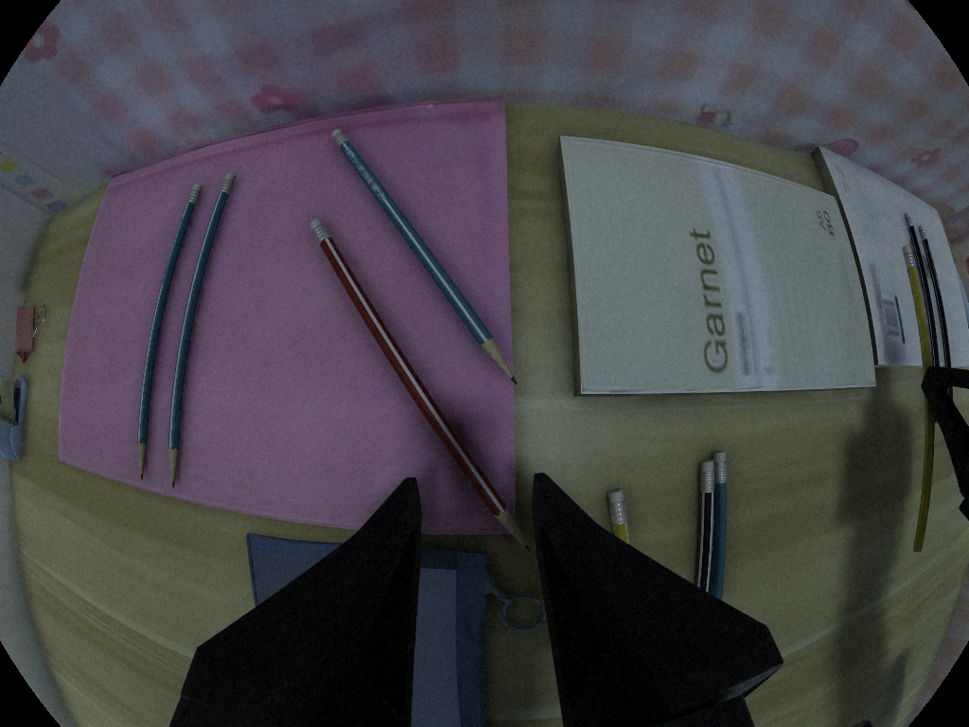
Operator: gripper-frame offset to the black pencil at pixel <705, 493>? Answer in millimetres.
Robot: Right by 107 mm, down by 43 mm, forward by 27 mm.
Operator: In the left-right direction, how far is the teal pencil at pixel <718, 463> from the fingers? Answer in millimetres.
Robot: Right by 115 mm.
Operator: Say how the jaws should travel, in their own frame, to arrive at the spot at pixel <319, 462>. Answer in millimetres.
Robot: Left by 70 mm, down by 31 mm, forward by 48 mm.
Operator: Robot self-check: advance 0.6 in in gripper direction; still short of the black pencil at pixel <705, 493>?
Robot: Yes.
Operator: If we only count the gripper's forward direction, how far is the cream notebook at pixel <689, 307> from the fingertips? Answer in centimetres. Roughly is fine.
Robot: About 7 cm.
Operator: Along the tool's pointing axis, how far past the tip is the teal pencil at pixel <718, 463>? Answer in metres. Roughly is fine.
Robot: About 0.03 m.
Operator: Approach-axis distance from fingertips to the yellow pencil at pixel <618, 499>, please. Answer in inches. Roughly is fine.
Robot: About 1 in.
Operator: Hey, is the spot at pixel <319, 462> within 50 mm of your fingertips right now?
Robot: No.
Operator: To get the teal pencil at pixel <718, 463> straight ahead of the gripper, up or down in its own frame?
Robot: Down.
